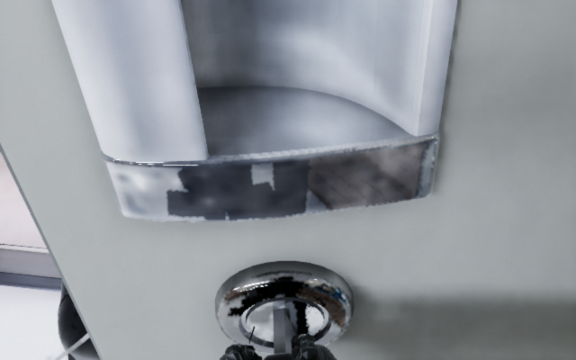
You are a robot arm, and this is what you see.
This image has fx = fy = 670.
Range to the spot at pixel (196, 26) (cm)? That's 8.5 centimeters.
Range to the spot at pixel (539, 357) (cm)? That's 12.5 centimeters.
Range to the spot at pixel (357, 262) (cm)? That's 10.3 centimeters.
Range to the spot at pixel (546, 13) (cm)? That's 7.3 centimeters.
